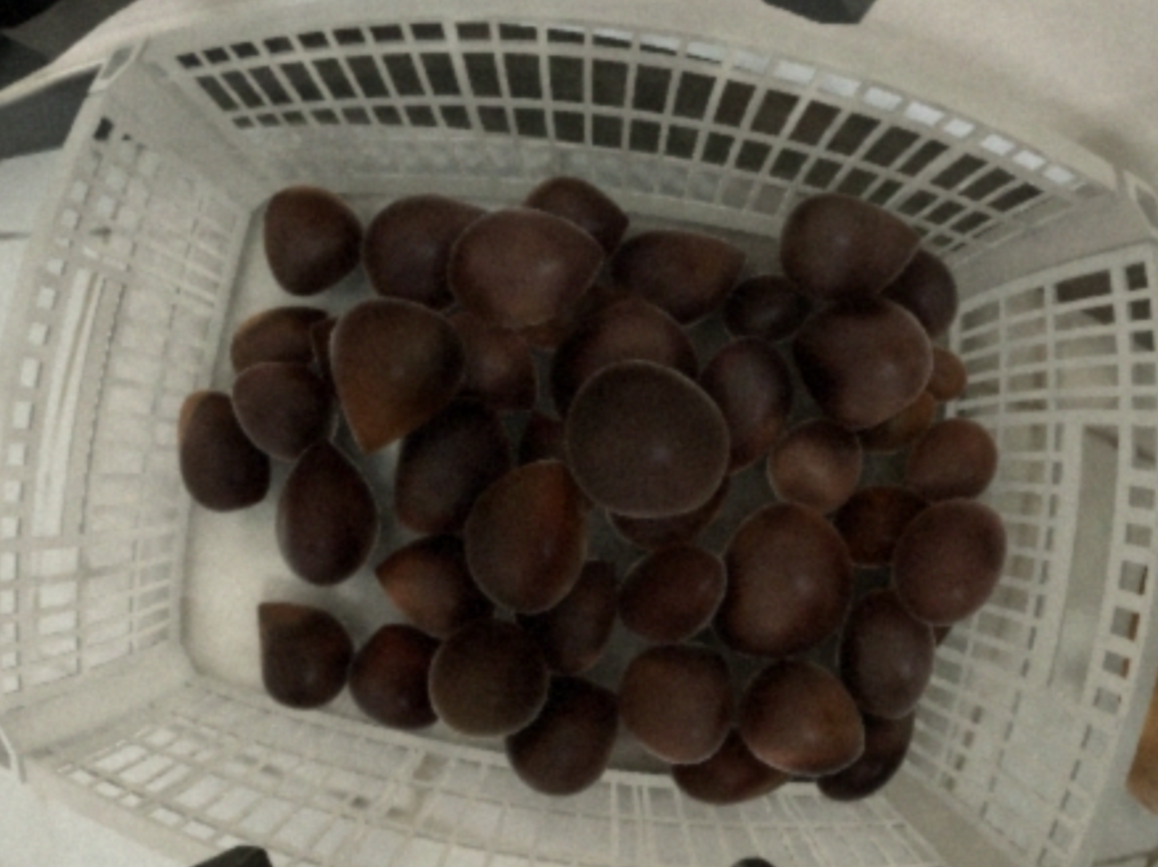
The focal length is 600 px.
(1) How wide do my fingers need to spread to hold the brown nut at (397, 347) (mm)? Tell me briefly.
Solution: Maybe 49 mm.
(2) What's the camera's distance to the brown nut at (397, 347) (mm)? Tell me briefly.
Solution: I'd estimate 193 mm.
